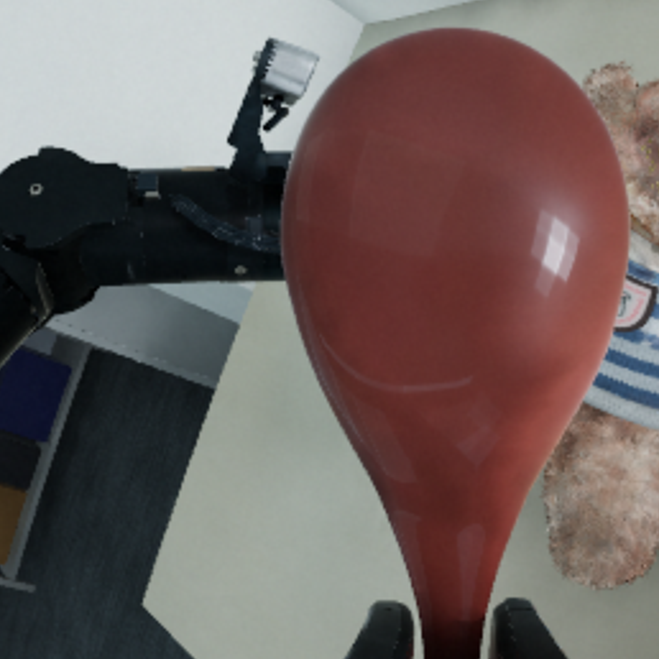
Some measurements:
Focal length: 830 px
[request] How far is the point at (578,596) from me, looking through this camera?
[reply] Roughly 47.0 cm.
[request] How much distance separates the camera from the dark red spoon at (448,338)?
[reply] Roughly 8.8 cm.
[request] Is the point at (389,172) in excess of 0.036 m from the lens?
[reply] Yes.
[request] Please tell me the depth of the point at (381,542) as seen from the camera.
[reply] Roughly 61.7 cm.
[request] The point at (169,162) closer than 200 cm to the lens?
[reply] Yes.
